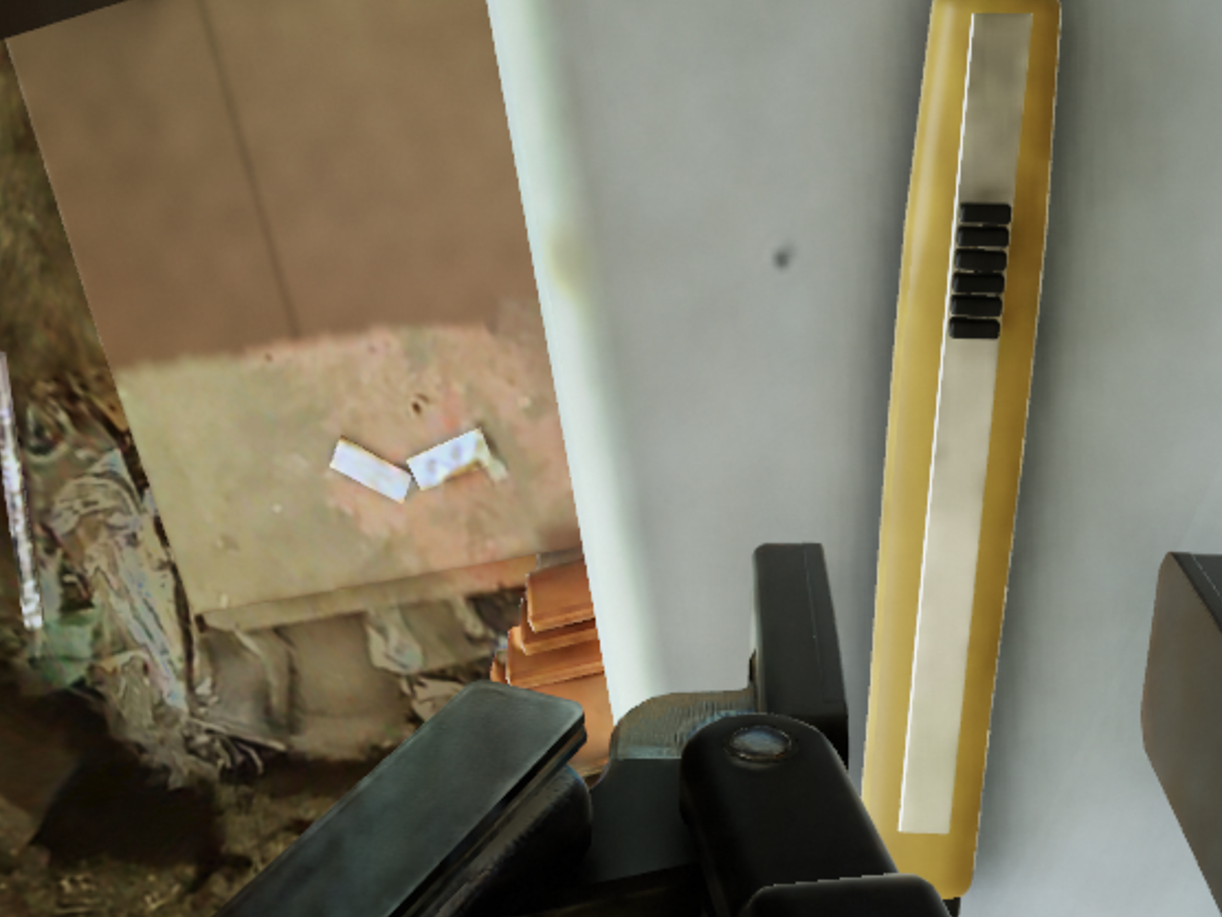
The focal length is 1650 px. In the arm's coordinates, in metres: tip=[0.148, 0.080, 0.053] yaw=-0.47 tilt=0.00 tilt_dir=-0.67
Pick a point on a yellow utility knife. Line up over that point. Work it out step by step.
Yellow utility knife: pixel (943, 306)
Going straight down, the gripper lands at: (947, 528)
Gap right in the image ≈ -0.002 m
Gap up in the image ≈ 0.027 m
Image right, in the arm's axes = (cos(yaw), sin(yaw)) = (cos(-0.47), sin(-0.47)) = (0.892, -0.453)
Image up, in the arm's axes = (-sin(yaw), cos(yaw)) = (0.453, 0.892)
Move = gap right × image right + gap up × image up = -0.002 × (0.892, -0.453) + 0.027 × (0.453, 0.892) = (0.010, 0.025) m
Target = tip + move = (0.148, 0.080) + (0.010, 0.025) = (0.158, 0.105) m
Distance to move = √(0.010² + 0.025²) = 0.027 m
Already lined up (within 0.02 m)? 0.027 ≥ 0.02, so no
